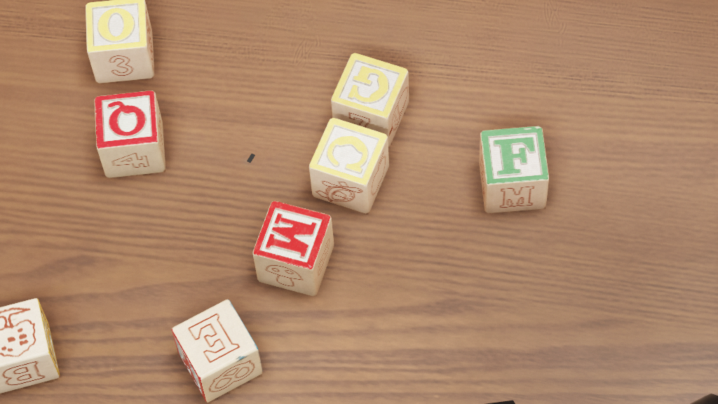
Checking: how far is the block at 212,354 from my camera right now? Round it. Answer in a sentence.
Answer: Looking through the camera, the block at 212,354 is about 88 cm away.
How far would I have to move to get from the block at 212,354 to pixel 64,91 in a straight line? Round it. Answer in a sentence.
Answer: Measured point to point, the block at 212,354 and pixel 64,91 are 18 cm apart.
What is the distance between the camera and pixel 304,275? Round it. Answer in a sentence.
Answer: In camera coordinates, pixel 304,275 has a depth of 90 cm.
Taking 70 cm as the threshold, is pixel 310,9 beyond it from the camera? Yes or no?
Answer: yes
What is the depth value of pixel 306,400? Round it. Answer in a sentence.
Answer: In this image, the depth of pixel 306,400 is roughly 90 cm.
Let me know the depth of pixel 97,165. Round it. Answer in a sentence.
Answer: Pixel 97,165 is at a depth of 96 cm.
